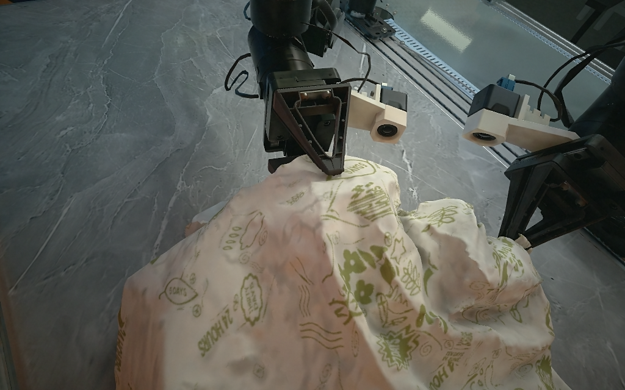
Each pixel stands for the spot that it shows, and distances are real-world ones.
Prompt: how far pixel (127,293) from pixel (53,322)
Tell me briefly.
Response: About 12.9 cm apart.

Prompt: Please verify whether the lens is less than 14 cm from pixel (127,293). Write 1 for yes and 0 for no.
Response: 0

Prompt: Has pixel (372,319) got more than 12 cm of space between it and the camera? Write 1 for yes and 0 for no.
Response: 1

Prompt: When you look at this photo, can you tell me which of the two, pixel (301,384) or pixel (132,280), is positioned farther away from the camera that took it? Tell me briefly.
Response: Pixel (132,280), by depth.

